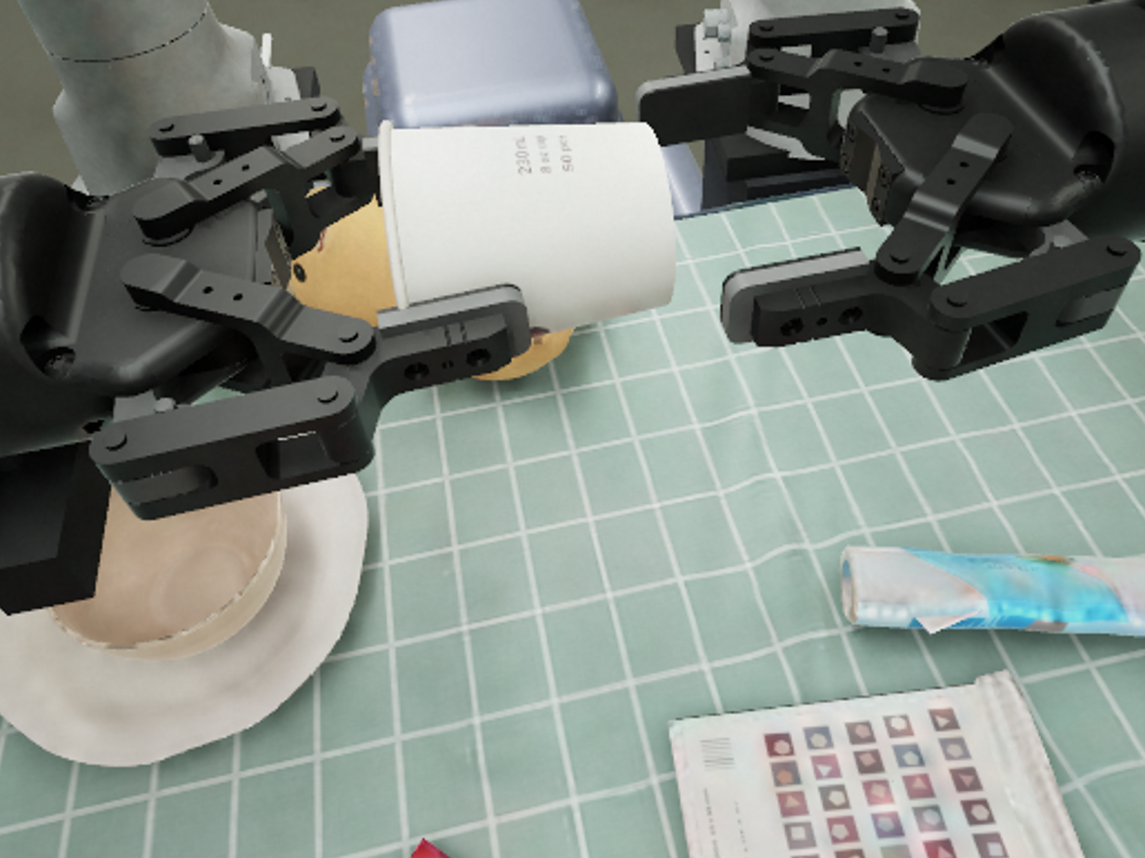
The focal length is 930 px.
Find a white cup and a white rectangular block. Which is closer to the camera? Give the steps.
White cup: at (590, 232), depth ~ 24.6 cm
White rectangular block: at (814, 803), depth ~ 41.6 cm
Depths: 24.6 < 41.6
Closer: white cup
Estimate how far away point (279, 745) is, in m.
0.46
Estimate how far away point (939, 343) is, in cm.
23.3
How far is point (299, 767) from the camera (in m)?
0.45
